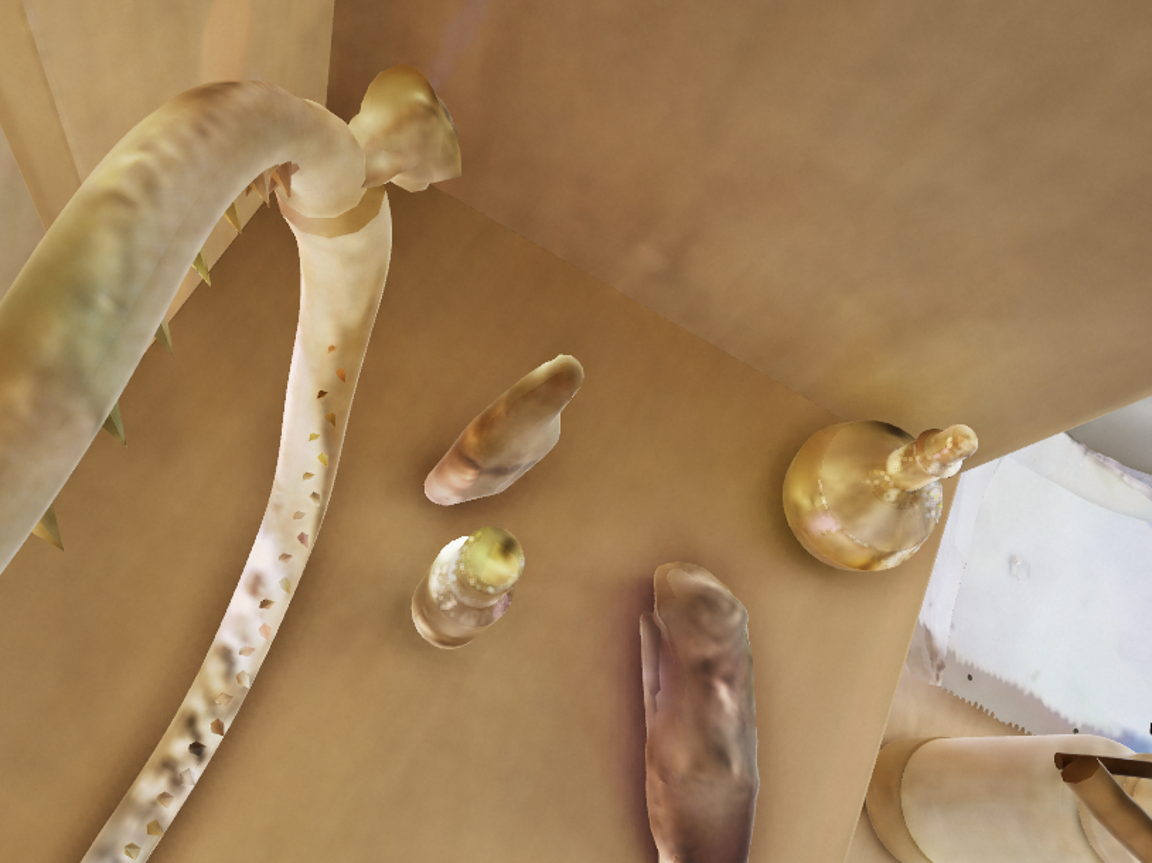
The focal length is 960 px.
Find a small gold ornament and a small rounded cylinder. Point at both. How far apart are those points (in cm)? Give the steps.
Small gold ornament: pixel (842, 471), depth ≈ 25.6 cm
Small rounded cylinder: pixel (483, 573), depth ≈ 20.0 cm
Gap in the image plane ≈ 9.8 cm
Depth gap = 25.6 − 20.0 = 5.6 cm
Straight-line distance = √(gap in the image plane² + depth gap²) = √(9.8² + 5.6²) = 11.3 cm
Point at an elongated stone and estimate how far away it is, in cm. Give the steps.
Pixel: (718, 785)
Edges: (646, 727), (755, 723)
Size in pixels = √((755 − 646)² + (727 − 723)²) = 109 px
True size ≈ 2.6 cm
Depth = focal length × true size ÷ size in pixels = 960 × 2.6 ÷ 109 = 22.9 cm
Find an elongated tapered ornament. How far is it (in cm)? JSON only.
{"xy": [486, 460], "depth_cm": 22.7}
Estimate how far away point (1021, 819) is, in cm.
58.1
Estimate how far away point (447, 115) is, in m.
0.183
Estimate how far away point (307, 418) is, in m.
0.207
